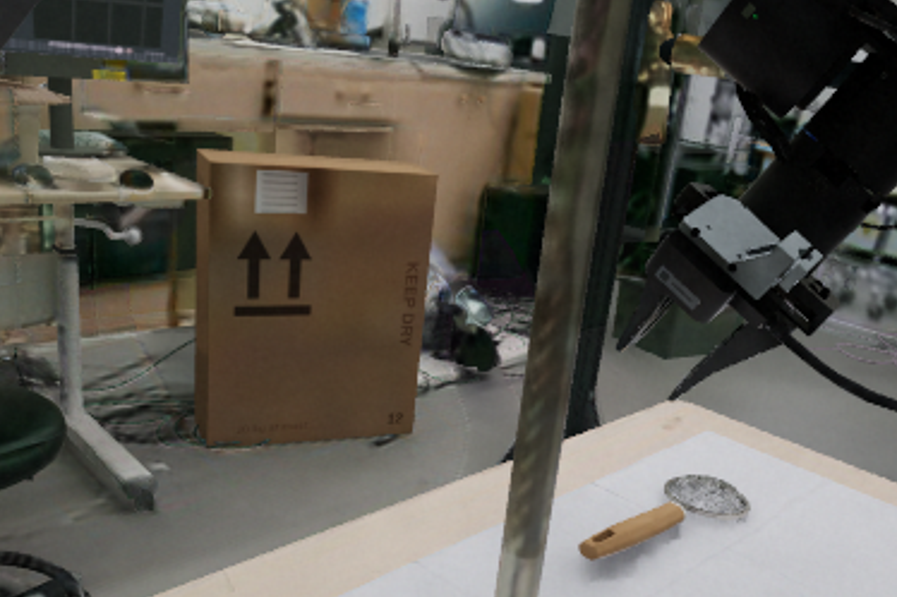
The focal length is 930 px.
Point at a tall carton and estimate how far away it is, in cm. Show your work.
Position in the image: (291, 243)
Edges: (313, 440), (317, 156)
Span in the image = √((317 − 313)² + (440 − 156)²) = 284 px
Actual span ≈ 66.4 cm
Depth = focal length × actual span ÷ span in the image = 930 × 66.4 ÷ 284 = 217.4 cm
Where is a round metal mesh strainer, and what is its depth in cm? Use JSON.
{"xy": [593, 550], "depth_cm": 63.3}
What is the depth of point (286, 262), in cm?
204.3
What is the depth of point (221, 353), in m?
2.06
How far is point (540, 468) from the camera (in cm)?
34.9
